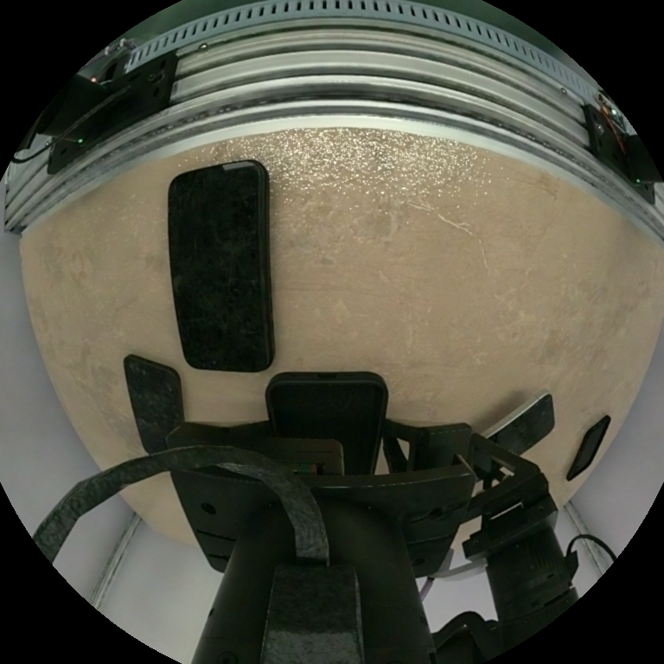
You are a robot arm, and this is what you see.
Operator: Work out how far the black phone seen at (201, 252) is from the spot at (220, 114). A rough figure will do.
Robot: ~13 cm
Operator: Depth reading at the spot at (422, 547)? A rough figure will do.
Robot: 6 cm or so.
Operator: How far does the black phone seen at (201, 252) lie from the point of view of this shot? A rough figure will do.
Robot: The depth is 15 cm.
